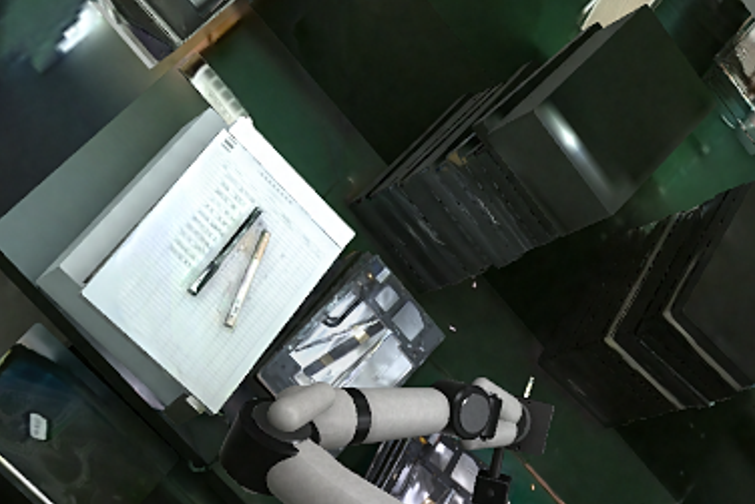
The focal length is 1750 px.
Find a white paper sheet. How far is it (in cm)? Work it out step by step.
Pixel: (231, 171)
Endpoints: (156, 205), (288, 320)
Span in pixels = √((288 − 156)² + (320 − 205)²) = 175 px
True span ≈ 20.8 cm
Depth = focal length × true span / span in pixels = 1750 × 20.8 / 175 = 208.0 cm
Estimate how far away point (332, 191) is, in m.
2.358
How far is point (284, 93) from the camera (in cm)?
234.1
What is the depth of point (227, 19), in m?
2.311
